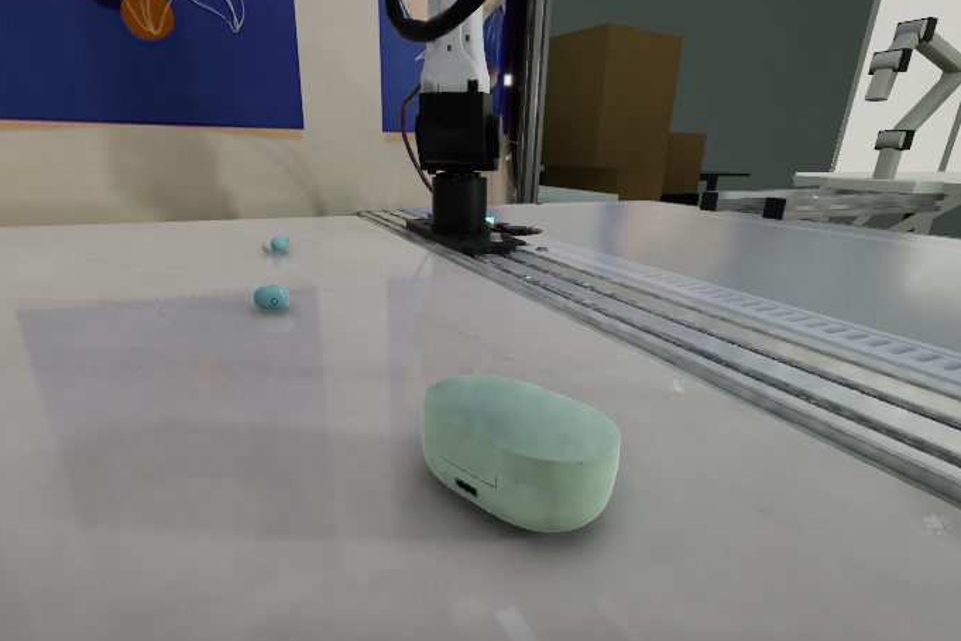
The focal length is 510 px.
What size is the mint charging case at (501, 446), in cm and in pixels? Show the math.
Real span ≈ 5.4 cm
Edge pixels: (422, 420), (613, 484)
Span in the image = √((613 - 422)² + (484 - 420)²) = 201 px
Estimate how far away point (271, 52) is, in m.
0.739
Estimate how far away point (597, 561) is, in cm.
12.7
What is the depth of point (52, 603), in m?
0.114
